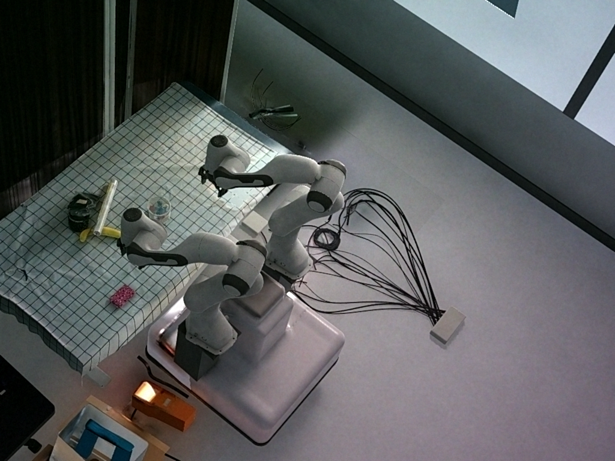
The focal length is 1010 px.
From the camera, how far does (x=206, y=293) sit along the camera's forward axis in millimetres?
3810

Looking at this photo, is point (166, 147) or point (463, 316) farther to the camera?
point (463, 316)

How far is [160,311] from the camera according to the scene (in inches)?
168.39

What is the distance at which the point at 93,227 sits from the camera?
432.1cm

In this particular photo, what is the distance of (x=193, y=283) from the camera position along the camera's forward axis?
386.2 cm

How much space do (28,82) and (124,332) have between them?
1114mm

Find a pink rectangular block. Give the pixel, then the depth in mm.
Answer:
(124, 292), 4193 mm

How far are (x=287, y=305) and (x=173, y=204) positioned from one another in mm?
679

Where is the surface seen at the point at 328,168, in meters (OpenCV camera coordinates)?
(0.079, -0.237, 3.859)

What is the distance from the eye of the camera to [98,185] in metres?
4.475

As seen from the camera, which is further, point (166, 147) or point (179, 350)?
point (166, 147)

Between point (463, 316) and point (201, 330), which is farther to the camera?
point (463, 316)

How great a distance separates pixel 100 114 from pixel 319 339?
56.40 inches

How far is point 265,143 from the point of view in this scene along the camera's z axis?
4.758 metres

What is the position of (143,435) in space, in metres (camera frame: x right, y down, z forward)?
(-0.730, 0.912, 4.493)

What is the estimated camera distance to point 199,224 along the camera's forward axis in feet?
14.612

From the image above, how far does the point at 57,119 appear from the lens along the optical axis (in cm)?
447.7

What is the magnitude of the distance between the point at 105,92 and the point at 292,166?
111.2 cm

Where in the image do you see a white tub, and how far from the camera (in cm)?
(77, 423), 439.8 cm
